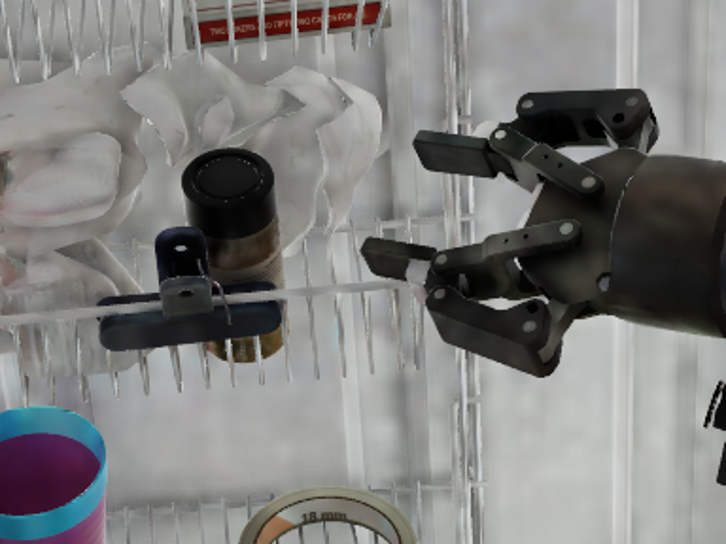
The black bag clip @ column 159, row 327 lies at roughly 1.39 m from the camera.
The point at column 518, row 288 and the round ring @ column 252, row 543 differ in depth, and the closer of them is the point at column 518, row 288.
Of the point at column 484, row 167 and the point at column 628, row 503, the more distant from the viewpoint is the point at column 628, row 503.
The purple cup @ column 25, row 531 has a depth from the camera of 1.50 m.
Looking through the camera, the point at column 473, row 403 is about 1.61 m away.
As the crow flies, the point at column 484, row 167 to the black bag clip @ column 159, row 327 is 0.17 m.
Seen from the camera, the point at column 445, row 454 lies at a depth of 1.65 m.
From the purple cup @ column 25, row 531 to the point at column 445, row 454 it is 0.26 m.
